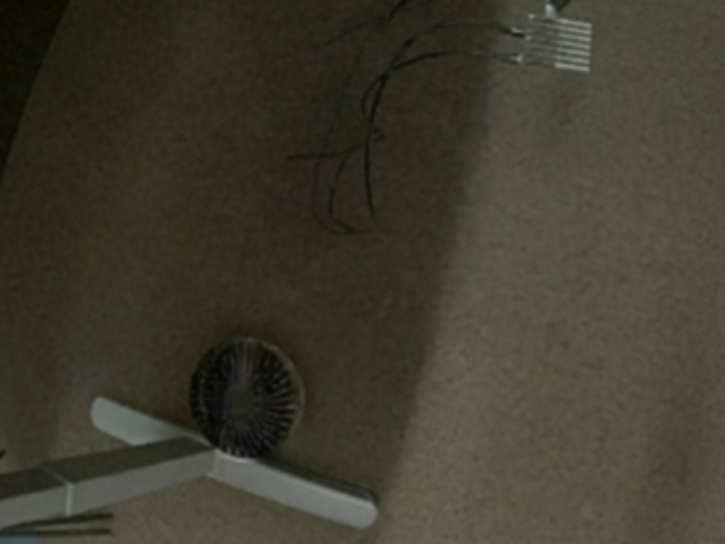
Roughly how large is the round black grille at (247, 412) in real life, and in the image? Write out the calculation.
True span ≈ 21.0 cm
Edge pixels: (247, 338), (247, 457)
Span in the image = 457 - 338 = 119 px
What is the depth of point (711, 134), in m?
0.716
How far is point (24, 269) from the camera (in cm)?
114.0
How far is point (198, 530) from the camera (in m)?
0.928
